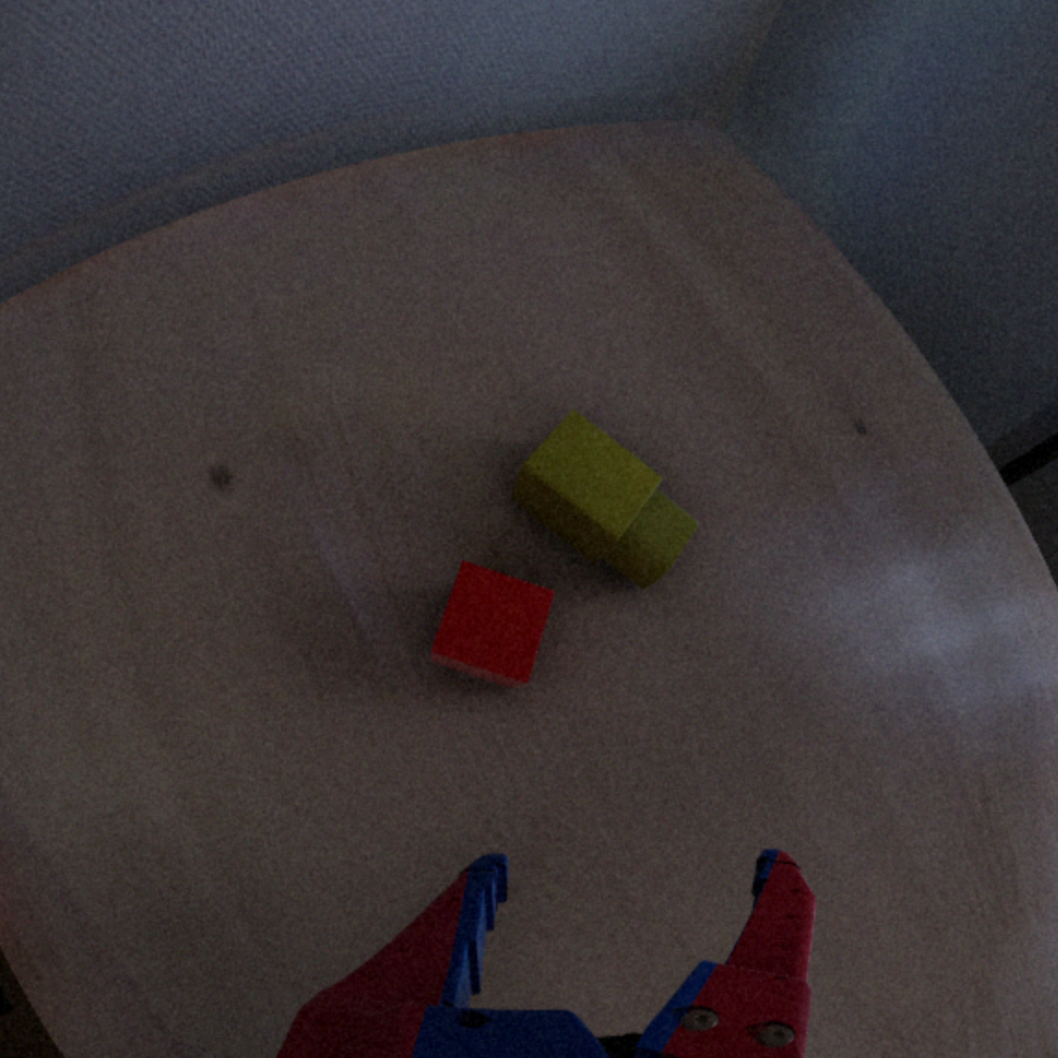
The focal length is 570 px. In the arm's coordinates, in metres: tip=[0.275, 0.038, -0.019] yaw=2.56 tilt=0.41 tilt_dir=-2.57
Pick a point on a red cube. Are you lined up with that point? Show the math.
Red cube: pixel (491, 624)
Going straight down, the gripper lands at: (524, 821)
Gap right in the image ≈ -0.015 m
Gap up in the image ≈ 0.067 m
Image right, in the arm's axes = (cos(yaw), sin(yaw)) = (cos(2.56), sin(2.56)) = (-0.836, 0.549)
Image up, in the arm's axes = (-sin(yaw), cos(yaw)) = (-0.549, -0.836)
Move = gap right × image right + gap up × image up = -0.015 × (-0.836, 0.549) + 0.067 × (-0.549, -0.836) = (-0.024, -0.064) m
New position = tip + move = (0.275, 0.038) + (-0.024, -0.064) = (0.251, -0.026) m
Length of the move = √((-0.024)² + (-0.064)²) = 0.068 m
Lined up (within 0.02 m)? 0.068 ≥ 0.02, so no
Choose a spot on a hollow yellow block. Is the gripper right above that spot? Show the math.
Hollow yellow block: pixel (579, 457)
Going straight down, the gripper lands at: (524, 821)
Gap right in the image ≈ 0.014 m
Gap up in the image ≈ 0.124 m
Image right, in the arm's axes = (cos(yaw), sin(yaw)) = (cos(2.56), sin(2.56)) = (-0.836, 0.549)
Image up, in the arm's axes = (-sin(yaw), cos(yaw)) = (-0.549, -0.836)
Move = gap right × image right + gap up × image up = 0.014 × (-0.836, 0.549) + 0.124 × (-0.549, -0.836) = (-0.080, -0.096) m
New position = tip + move = (0.275, 0.038) + (-0.080, -0.096) = (0.195, -0.058) m
Length of the move = √((-0.080)² + (-0.096)²) = 0.125 m
Lined up (within 0.02 m)? 0.125 ≥ 0.02, so no
